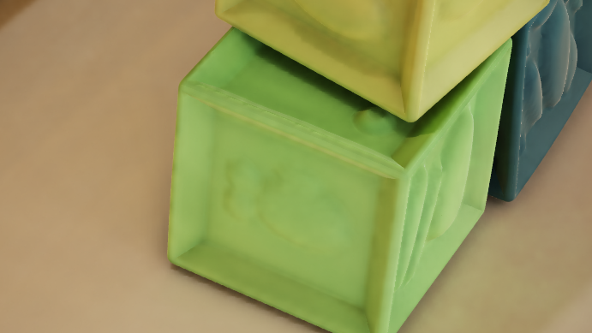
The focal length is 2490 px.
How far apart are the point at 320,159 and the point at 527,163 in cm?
8.2

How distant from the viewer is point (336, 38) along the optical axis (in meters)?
0.518

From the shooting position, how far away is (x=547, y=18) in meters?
0.566

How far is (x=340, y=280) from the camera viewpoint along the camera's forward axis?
0.536m

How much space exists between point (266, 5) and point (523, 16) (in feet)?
0.185

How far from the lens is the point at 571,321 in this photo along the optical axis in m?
0.551

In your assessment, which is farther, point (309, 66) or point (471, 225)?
point (471, 225)

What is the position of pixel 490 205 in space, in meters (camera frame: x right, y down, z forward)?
(0.045, 0.009, 0.576)

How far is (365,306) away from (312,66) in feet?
0.178

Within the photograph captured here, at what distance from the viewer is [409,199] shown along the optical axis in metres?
0.521

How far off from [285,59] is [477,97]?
0.146 ft

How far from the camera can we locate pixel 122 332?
0.539m

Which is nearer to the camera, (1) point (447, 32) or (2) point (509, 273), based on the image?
(1) point (447, 32)

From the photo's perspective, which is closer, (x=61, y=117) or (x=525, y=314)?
(x=525, y=314)

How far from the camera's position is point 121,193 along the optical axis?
57.0cm

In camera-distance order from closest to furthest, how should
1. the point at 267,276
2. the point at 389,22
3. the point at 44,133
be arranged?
1. the point at 389,22
2. the point at 267,276
3. the point at 44,133

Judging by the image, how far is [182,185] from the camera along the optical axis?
536mm

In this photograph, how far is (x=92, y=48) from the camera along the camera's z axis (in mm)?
607

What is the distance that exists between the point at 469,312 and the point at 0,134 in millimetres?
119

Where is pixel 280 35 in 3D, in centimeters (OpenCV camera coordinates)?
(-0.3, -2.8, 52.5)

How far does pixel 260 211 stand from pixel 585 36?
110 millimetres

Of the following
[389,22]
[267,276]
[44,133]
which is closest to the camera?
[389,22]

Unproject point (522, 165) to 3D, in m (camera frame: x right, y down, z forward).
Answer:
(0.053, 0.000, 0.579)
